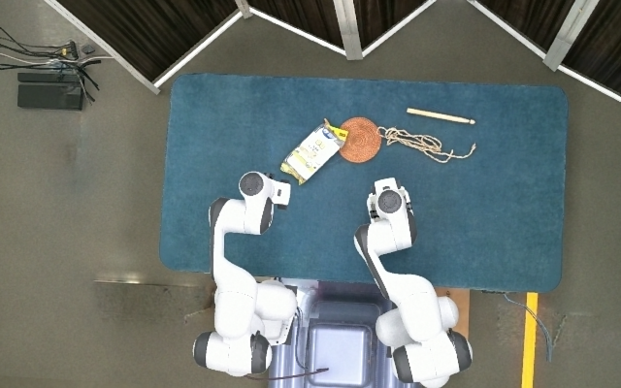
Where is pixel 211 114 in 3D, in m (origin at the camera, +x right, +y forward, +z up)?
(-0.354, 3.380, 0.281)

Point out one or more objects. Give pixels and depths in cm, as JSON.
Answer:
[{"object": "beige twisted rope", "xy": [432, 149], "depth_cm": 328.2}, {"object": "orange brown woven round coaster", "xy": [359, 150], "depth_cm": 330.7}, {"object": "light wooden stick", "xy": [424, 113], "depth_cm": 328.7}]

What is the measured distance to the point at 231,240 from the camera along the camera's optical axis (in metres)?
3.32

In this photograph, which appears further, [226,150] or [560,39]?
[560,39]

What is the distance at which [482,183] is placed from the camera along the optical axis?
10.682 ft

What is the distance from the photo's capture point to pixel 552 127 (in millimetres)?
3252

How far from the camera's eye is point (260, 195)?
269.1 cm

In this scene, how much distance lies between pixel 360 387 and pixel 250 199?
2.923 feet

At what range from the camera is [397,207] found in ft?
8.85

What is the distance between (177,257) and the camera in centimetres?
333.7

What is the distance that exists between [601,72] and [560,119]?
0.58m

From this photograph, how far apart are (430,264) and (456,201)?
23.4 centimetres

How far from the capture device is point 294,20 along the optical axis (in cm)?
389.3

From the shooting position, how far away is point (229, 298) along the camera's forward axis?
2578 millimetres

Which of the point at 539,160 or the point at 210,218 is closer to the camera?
the point at 210,218

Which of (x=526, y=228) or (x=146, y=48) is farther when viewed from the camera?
(x=146, y=48)

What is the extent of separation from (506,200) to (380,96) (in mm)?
562

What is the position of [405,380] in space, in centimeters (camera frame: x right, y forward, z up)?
(25.3, 254.1, -50.0)
